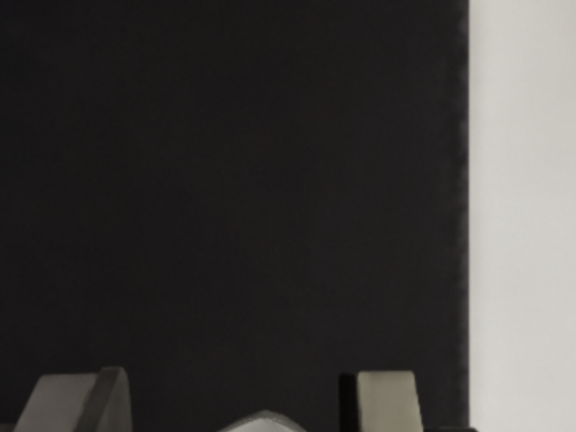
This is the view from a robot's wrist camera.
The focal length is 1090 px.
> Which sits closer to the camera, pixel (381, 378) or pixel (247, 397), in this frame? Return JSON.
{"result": "pixel (381, 378)"}
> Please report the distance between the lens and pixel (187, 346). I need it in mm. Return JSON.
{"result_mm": 151}
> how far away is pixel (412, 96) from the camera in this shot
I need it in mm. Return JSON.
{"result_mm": 133}
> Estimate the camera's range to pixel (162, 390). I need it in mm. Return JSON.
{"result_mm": 155}
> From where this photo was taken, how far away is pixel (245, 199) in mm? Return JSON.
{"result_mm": 140}
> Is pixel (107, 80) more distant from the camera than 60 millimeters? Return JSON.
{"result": true}
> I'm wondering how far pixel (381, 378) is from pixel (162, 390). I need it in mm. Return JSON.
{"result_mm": 70}
